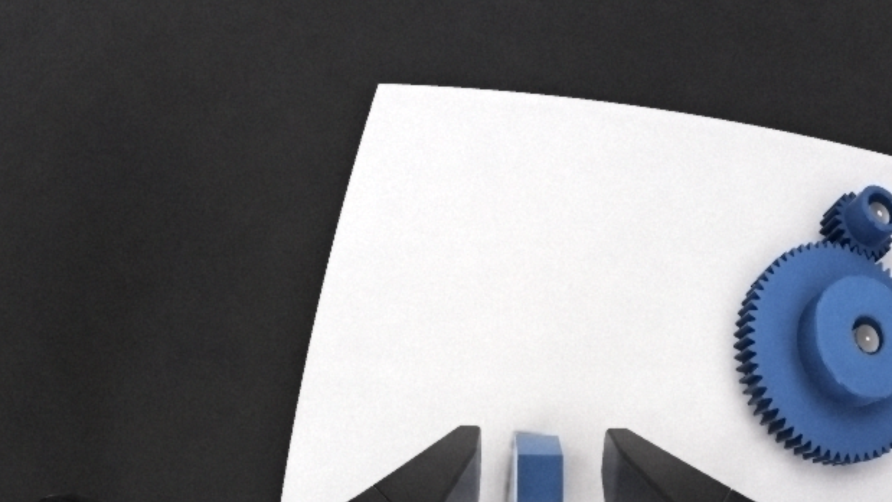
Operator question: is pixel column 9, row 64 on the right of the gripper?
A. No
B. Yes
A
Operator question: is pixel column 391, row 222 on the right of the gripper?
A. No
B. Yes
A
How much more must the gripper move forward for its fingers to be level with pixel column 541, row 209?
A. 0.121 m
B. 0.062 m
B
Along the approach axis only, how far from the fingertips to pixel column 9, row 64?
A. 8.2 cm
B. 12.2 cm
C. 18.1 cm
B
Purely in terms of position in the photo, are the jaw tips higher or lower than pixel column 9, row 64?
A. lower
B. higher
A
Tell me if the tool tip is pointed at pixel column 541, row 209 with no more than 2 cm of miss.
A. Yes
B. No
B
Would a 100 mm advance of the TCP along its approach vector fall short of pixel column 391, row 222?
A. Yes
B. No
B
